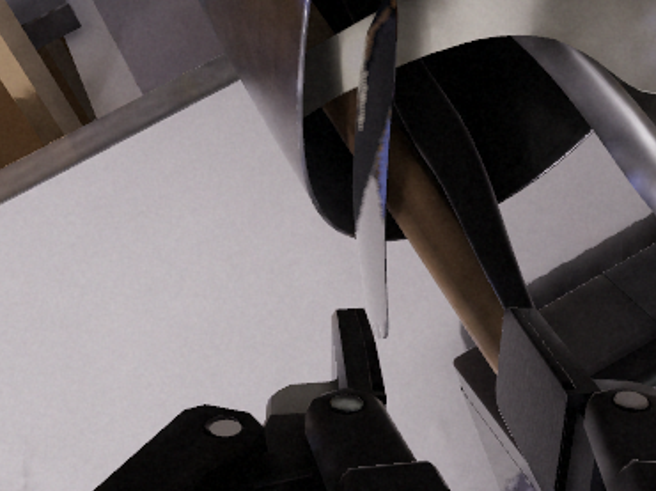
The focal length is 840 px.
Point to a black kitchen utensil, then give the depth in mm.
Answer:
[468, 185], 259 mm

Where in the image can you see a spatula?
[380, 128]

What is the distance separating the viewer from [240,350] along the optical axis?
0.464 metres

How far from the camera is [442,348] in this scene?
1.732 feet

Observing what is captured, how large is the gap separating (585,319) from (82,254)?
281mm

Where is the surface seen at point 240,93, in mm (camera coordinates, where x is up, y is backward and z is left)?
(69, -379, 40)

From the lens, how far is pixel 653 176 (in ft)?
0.757

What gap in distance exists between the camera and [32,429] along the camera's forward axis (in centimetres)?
43.8

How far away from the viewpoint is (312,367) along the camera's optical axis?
493mm

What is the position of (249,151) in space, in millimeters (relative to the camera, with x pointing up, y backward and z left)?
(44, -397, 37)

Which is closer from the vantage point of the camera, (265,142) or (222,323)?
(265,142)

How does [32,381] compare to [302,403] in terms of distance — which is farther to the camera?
[32,381]

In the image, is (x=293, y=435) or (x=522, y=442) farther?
(x=522, y=442)

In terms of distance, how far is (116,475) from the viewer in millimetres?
104

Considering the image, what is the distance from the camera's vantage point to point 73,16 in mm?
571

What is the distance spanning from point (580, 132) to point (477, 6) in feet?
0.176

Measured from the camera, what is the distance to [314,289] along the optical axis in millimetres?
461

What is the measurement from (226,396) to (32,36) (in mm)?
284

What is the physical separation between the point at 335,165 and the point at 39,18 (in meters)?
0.340
